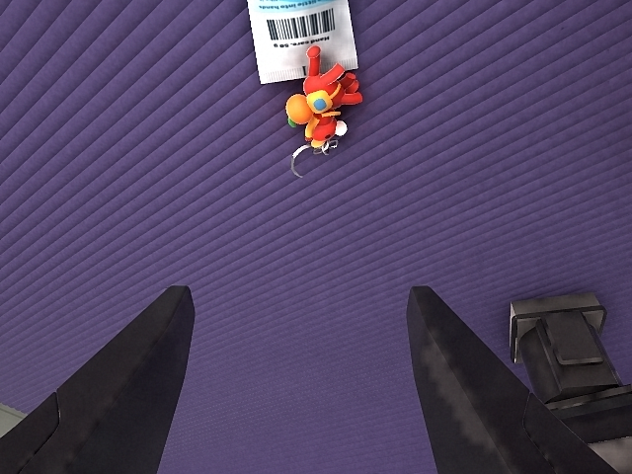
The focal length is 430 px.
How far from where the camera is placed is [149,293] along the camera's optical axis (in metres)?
0.360

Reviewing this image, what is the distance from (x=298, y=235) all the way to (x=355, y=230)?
0.133 ft

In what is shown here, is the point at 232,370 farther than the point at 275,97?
Yes

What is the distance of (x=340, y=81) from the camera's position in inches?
8.60

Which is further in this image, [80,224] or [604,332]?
[604,332]

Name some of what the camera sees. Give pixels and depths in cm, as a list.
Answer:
- red animal key ring (333, 94): 21.4 cm

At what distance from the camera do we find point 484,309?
348mm

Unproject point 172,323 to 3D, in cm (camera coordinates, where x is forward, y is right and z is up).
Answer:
(8.8, -3.0, -1.8)

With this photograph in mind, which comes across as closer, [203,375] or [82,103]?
[82,103]

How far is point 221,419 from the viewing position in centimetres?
52.2

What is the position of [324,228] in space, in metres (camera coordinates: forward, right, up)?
(0.298, 0.006, 0.006)

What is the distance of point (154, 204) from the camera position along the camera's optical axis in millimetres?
292

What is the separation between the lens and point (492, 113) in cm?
23.3

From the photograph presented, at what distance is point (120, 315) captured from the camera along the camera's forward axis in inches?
15.12

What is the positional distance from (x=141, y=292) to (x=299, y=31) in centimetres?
25.8

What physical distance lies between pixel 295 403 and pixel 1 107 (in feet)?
1.265

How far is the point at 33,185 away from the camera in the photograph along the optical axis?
28.6 cm

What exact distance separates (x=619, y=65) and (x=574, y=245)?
12.6 centimetres
